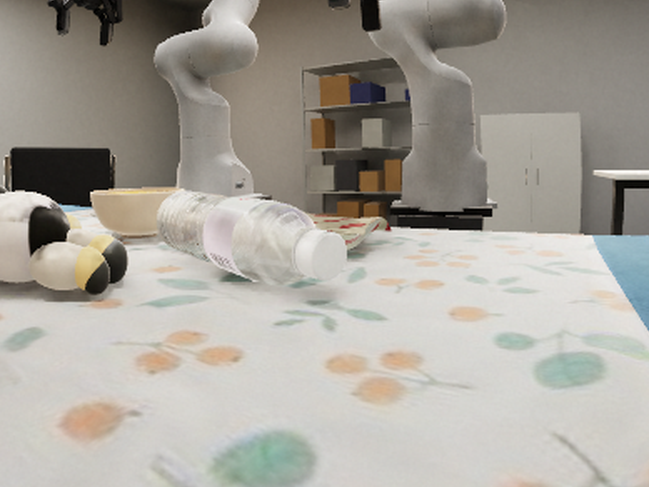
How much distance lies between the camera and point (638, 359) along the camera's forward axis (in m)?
0.149

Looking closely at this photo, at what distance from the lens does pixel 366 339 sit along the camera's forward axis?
8.19 inches

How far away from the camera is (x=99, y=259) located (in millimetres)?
251

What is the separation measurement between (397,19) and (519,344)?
62.9 cm

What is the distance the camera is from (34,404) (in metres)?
0.126

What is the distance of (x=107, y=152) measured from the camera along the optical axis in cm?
151.4

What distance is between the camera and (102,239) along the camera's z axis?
27.8 centimetres

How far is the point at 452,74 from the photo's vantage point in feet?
2.124

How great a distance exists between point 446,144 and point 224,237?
480 millimetres

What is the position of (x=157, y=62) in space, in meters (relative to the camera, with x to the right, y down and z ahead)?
(-0.366, -0.400, 0.848)

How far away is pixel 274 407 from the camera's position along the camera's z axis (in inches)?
5.68

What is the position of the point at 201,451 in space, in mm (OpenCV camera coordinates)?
(-33, 62, 113)

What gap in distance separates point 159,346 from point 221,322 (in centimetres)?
4.2

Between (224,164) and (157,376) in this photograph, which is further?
(224,164)

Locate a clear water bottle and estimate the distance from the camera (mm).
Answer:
(231, 222), 295 mm

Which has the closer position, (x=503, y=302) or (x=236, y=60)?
(x=503, y=302)

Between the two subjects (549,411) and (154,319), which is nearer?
(549,411)

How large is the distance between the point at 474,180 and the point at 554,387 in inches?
22.74
